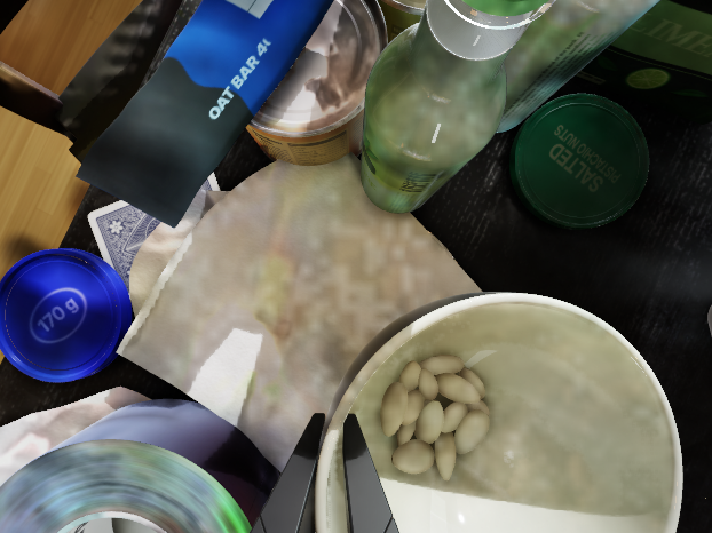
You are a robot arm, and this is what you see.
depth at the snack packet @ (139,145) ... 13 centimeters
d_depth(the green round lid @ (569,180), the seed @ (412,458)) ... 6 centimeters
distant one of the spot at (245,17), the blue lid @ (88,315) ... the blue lid @ (88,315)
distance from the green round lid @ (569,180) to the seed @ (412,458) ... 19 centimeters
